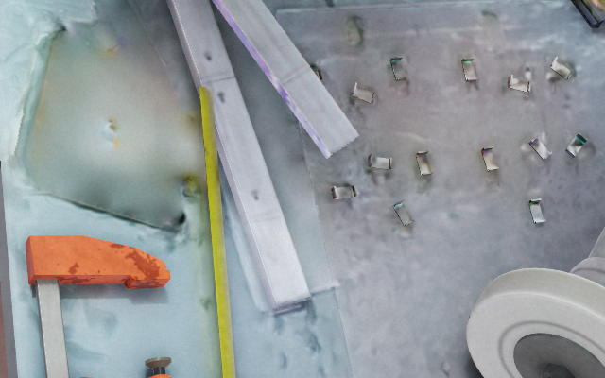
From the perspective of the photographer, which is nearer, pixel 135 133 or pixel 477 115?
pixel 135 133

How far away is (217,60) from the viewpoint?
150.3 cm

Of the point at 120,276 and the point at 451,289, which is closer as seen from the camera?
the point at 120,276

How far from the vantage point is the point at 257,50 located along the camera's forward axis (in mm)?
1482

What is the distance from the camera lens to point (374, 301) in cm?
149.6

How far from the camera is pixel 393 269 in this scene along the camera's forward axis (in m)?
1.509

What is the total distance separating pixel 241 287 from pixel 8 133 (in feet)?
0.588

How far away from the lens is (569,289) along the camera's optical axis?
4.602 ft

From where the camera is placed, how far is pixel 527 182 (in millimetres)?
1568

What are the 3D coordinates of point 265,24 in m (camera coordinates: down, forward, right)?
(-0.108, 1.490, -0.024)

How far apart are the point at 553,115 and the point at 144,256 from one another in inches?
13.22

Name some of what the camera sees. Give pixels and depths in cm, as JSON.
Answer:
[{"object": "metal profile", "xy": [311, 92], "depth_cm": 148.7}, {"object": "long yellow strip", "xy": [208, 137], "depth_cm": 148.0}, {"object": "orange bar clamp", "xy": [52, 250], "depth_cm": 140.7}]

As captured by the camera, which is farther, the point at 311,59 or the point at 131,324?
the point at 311,59

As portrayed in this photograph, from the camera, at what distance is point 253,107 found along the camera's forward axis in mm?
1513

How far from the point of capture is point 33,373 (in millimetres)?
1396

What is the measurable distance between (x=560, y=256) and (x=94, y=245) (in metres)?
0.337

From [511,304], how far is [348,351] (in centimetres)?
11.9

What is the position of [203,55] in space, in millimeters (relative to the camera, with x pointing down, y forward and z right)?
(-88, 1500, -65)
